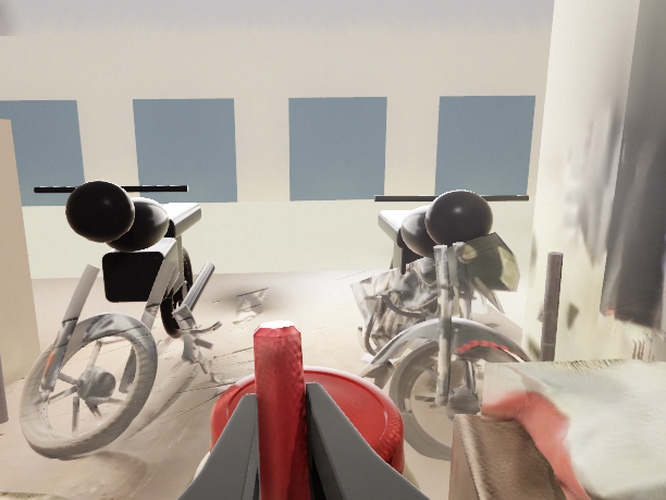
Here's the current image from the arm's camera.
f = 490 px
Question: Estimate how far from the lens the motorbike located at 443,254 is. Use a full sentence.
Answer: The depth at the motorbike located at 443,254 is 1906 mm.

Question: I need to know which of the point at 268,402 and the point at 41,419 is farther from the camera. Use a full sentence.
Answer: Of the point at 268,402 and the point at 41,419, the one with the larger depth is the point at 41,419.

Question: Checking: how far is the point at 570,389 from my camera right now? Tell me briefly.
Answer: The depth of the point at 570,389 is 312 mm.

Question: Compare the depth of the point at 558,437 and the point at 57,343; which is closer to the camera? Use a full sentence.
Answer: Between the point at 558,437 and the point at 57,343, the one that comes first in depth is the point at 558,437.

Question: I want to know how far the point at 239,425 is from the camera. Use a full sentence.
Answer: From the viewpoint of this photo, the point at 239,425 is 90 mm away.

Question: Could you check if the point at 317,374 is closer to the camera than 630 mm?
Answer: yes

